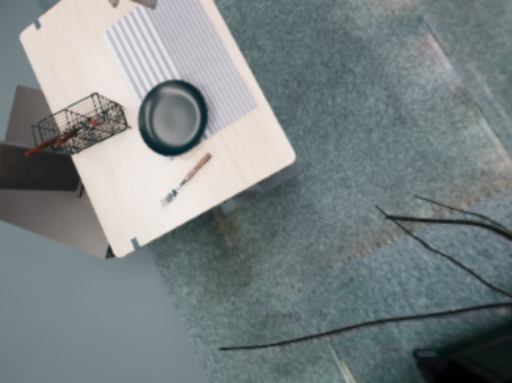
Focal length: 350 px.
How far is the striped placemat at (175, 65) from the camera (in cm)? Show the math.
True size: about 29.7 cm
Edges: (131, 90), (221, 41)
Size in the image = sqrt((221 - 131)^2 + (90 - 41)^2) = 102 px
Depth = focal length * true size / size in the image = 350 * 29.7 / 102 = 101.9 cm
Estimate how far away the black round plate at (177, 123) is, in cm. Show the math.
True size: about 21.1 cm
Edges: (172, 79), (172, 156)
Size in the image = 156 - 79 = 77 px
Depth = focal length * true size / size in the image = 350 * 21.1 / 77 = 95.9 cm
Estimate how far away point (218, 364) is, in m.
1.631
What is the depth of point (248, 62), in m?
1.616
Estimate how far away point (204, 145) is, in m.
0.947
